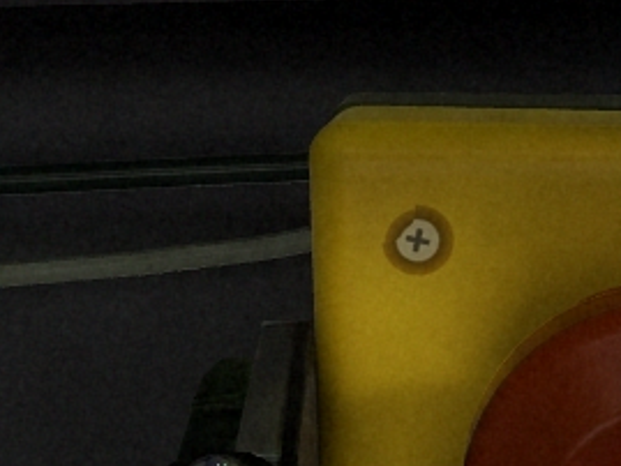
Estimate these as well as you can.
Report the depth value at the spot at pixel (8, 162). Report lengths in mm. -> It's about 261 millimetres away.
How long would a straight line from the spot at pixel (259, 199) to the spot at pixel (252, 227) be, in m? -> Close to 0.006 metres.
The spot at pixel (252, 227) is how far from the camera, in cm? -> The spot at pixel (252, 227) sits about 26.2 centimetres away.
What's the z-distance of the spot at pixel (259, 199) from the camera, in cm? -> The spot at pixel (259, 199) sits about 26.1 centimetres away.
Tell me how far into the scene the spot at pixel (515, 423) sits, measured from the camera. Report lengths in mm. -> 105 millimetres from the camera.
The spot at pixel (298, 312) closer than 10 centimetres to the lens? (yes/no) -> No.
